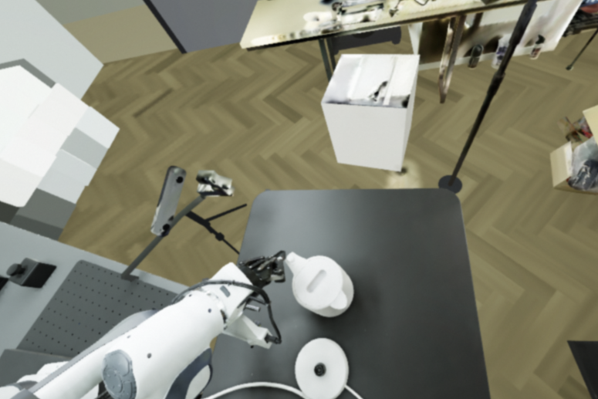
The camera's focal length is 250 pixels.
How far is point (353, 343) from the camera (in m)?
0.634
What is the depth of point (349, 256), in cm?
73.9
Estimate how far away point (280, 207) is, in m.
0.864
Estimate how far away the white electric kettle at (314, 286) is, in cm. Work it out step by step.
True size: about 12.1 cm
Opposite edges: (304, 307), (329, 258)
Apparent size = sqrt((329 - 304)^2 + (307 - 258)^2) = 55 px
Depth = focal length * true size / apparent size = 250 * 12.1 / 55 = 55.0 cm
